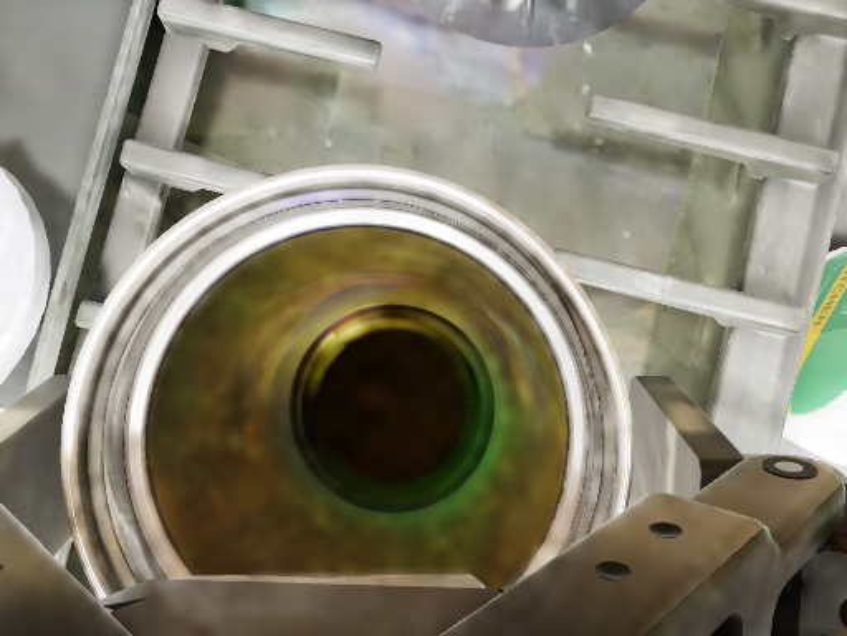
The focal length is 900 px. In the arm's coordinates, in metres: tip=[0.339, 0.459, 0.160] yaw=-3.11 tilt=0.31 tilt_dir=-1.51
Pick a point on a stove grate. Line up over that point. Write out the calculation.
Stove grate: pixel (793, 169)
Where the gripper would land: (397, 396)
Gap right in the picture ≈ 0.140 m
Gap up in the picture ≈ 0.081 m
Picture right, in the arm's axes = (cos(yaw), sin(yaw)) = (cos(-3.11), sin(-3.11)) = (-1.000, -0.032)
Picture up, in the arm's axes = (-sin(yaw), cos(yaw)) = (0.032, -1.000)
Move = gap right × picture right + gap up × picture up = 0.140 × (-1.000, -0.032) + 0.081 × (0.032, -1.000) = (-0.137, -0.085) m
Goal = tip + move = (0.339, 0.459) + (-0.137, -0.085) = (0.202, 0.374) m
Distance to move = √((-0.137)² + (-0.085)²) = 0.161 m
Lined up already (within 0.02 m)? 0.161 ≥ 0.02, so no
